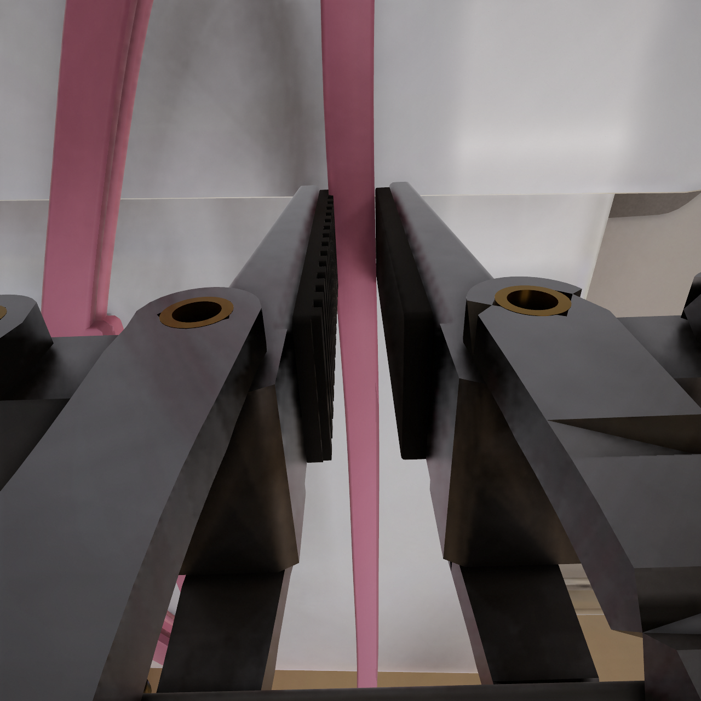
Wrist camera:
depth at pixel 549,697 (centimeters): 1.9
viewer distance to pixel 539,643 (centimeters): 4.3
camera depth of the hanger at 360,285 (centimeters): 11.1
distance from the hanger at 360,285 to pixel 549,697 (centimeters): 9.6
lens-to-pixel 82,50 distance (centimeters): 8.6
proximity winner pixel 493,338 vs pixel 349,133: pixel 493,338
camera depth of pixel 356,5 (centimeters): 8.2
